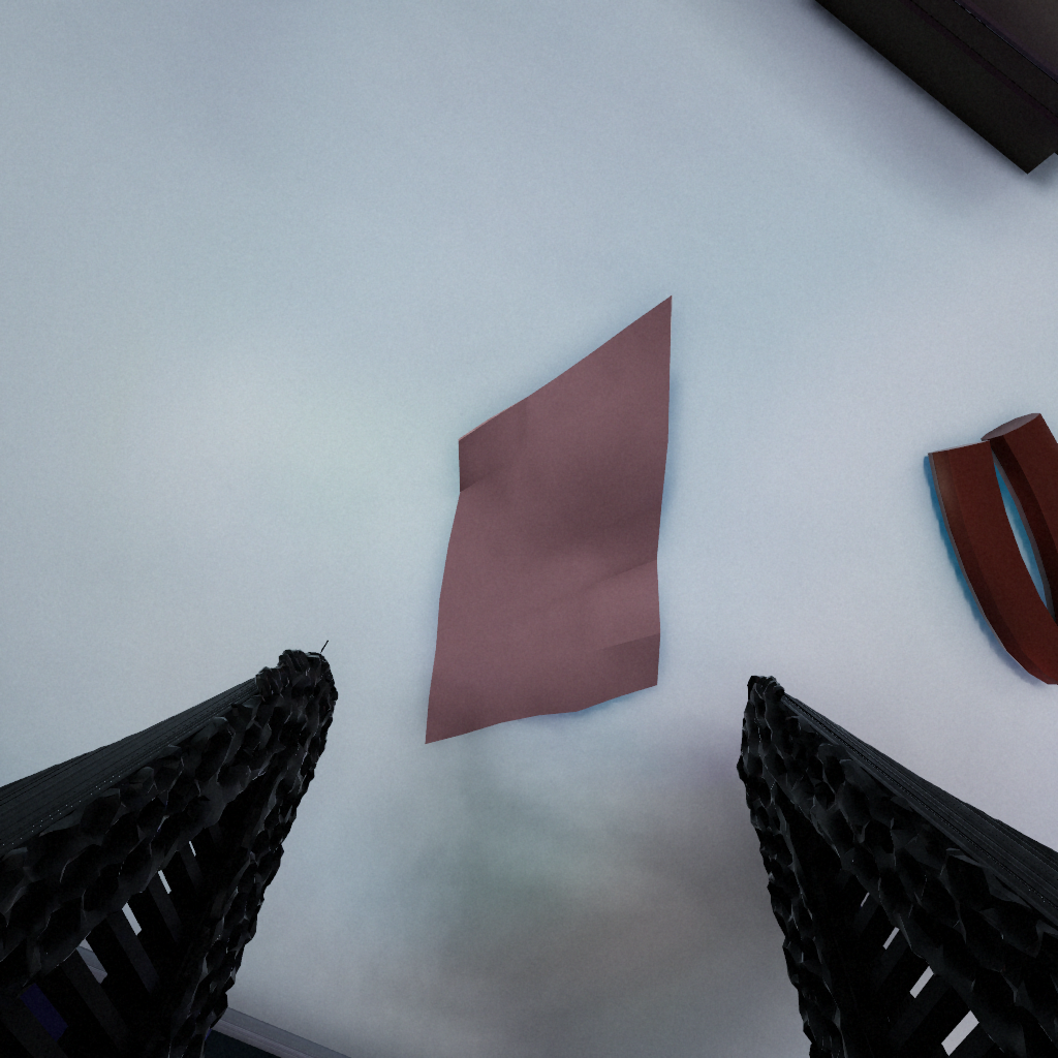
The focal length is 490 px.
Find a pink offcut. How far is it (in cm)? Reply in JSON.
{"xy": [587, 457], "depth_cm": 13.4}
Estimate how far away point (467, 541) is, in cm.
14.7
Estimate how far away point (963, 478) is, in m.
0.141
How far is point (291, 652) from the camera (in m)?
0.084
